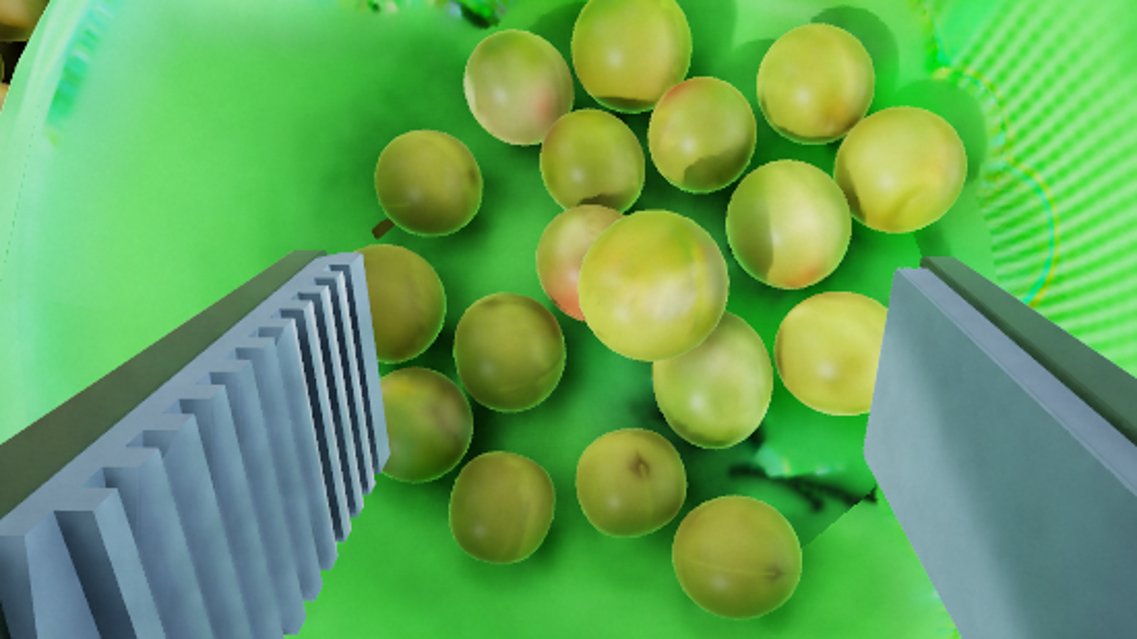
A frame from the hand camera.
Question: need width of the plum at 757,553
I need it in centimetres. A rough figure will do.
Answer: About 3 centimetres, judging by the image.

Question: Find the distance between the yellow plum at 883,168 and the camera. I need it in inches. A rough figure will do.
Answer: 8 inches or so.

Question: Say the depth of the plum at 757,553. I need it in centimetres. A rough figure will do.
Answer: Around 18 centimetres.

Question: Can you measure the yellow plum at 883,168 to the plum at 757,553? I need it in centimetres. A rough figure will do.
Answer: I get 11 centimetres.

